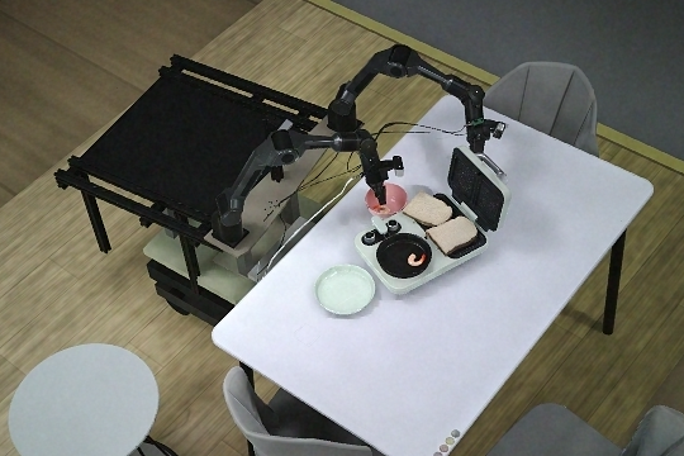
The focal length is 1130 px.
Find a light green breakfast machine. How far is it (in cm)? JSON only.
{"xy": [492, 210], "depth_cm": 335.6}
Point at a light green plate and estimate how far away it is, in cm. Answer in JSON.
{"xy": [356, 284], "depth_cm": 338.9}
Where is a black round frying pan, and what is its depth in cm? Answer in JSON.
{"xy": [399, 255], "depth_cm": 338.7}
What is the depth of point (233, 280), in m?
3.989
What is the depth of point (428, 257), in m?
3.365
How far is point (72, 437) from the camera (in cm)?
335.1
